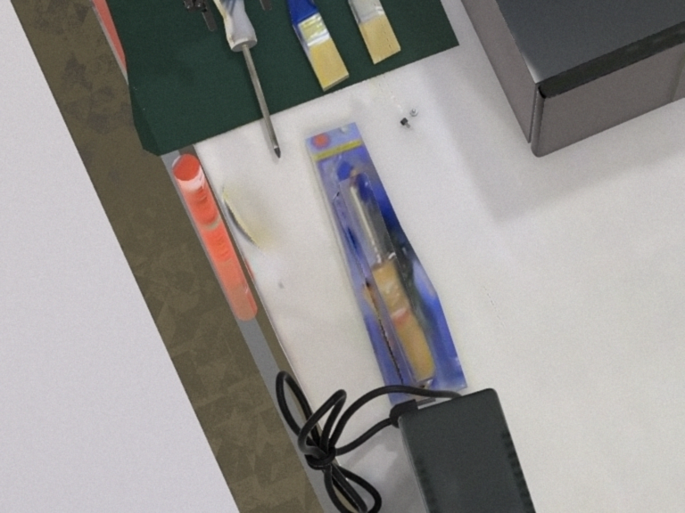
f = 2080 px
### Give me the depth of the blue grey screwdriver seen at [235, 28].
204 cm

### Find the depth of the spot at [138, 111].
205 cm

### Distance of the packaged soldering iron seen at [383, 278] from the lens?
198 cm

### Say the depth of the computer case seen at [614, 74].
186 cm

